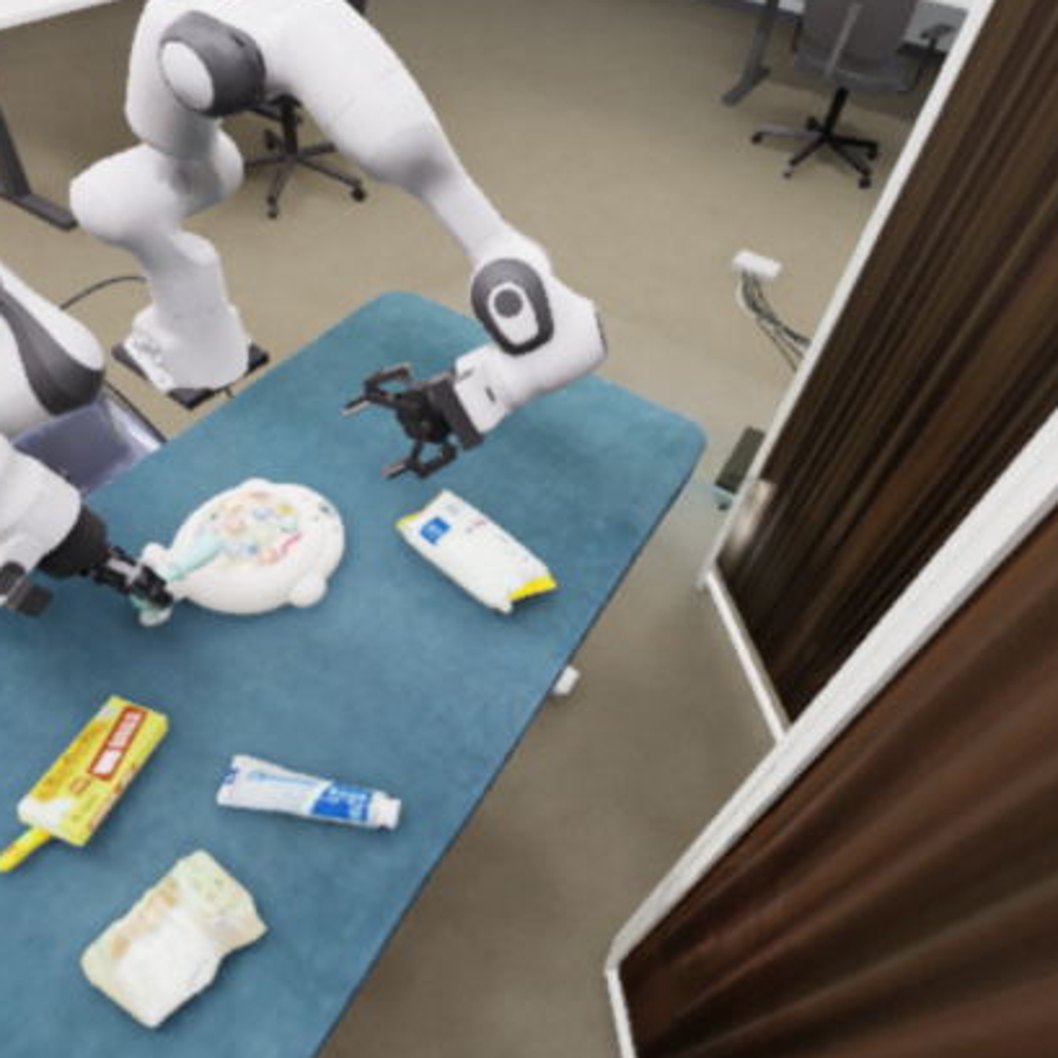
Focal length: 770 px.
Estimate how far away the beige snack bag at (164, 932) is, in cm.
74.1
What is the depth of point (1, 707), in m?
0.90
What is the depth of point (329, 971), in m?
0.75
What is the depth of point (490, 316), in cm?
85.9
